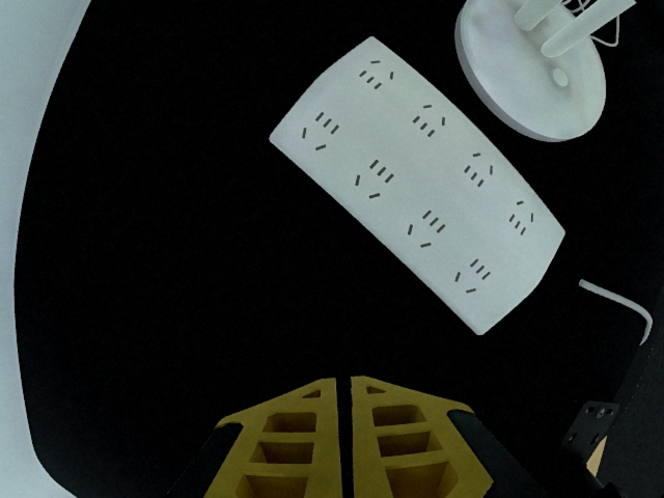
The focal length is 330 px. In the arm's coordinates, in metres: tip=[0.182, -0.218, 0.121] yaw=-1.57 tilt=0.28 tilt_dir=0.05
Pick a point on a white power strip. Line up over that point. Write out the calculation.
White power strip: at (483, 226)
Going straight down, the gripper lands at: (341, 282)
Gap right in the image ≈ 0.092 m
Gap up in the image ≈ 0.039 m
Image right, in the arm's axes = (cos(yaw), sin(yaw)) = (cos(-1.57), sin(-1.57)) = (0.001, -1.000)
Image up, in the arm's axes = (-sin(yaw), cos(yaw)) = (1.000, 0.001)
Move = gap right · image right + gap up · image up = 0.092 · (0.001, -1.000) + 0.039 · (1.000, 0.001) = (0.039, -0.092) m
New position = tip + move = (0.182, -0.218) + (0.039, -0.092) = (0.221, -0.310) m
Distance to move = √(0.039² + (-0.092)²) = 0.100 m
Lined up already (within 0.02 m)? 0.100 ≥ 0.02, so no
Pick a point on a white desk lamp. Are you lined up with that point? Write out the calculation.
White desk lamp: at (530, 62)
Going straight down, the gripper lands at: (341, 282)
Gap right in the image ≈ 0.161 m
Gap up in the image ≈ 0.170 m
Image right, in the arm's axes = (cos(yaw), sin(yaw)) = (cos(-1.57), sin(-1.57)) = (0.001, -1.000)
Image up, in the arm's axes = (-sin(yaw), cos(yaw)) = (1.000, 0.001)
Move = gap right · image right + gap up · image up = 0.161 · (0.001, -1.000) + 0.170 · (1.000, 0.001) = (0.170, -0.161) m
New position = tip + move = (0.182, -0.218) + (0.170, -0.161) = (0.352, -0.379) m
Distance to move = √(0.170² + (-0.161)²) = 0.234 m
Lined up (within 0.02 m)? 0.234 ≥ 0.02, so no
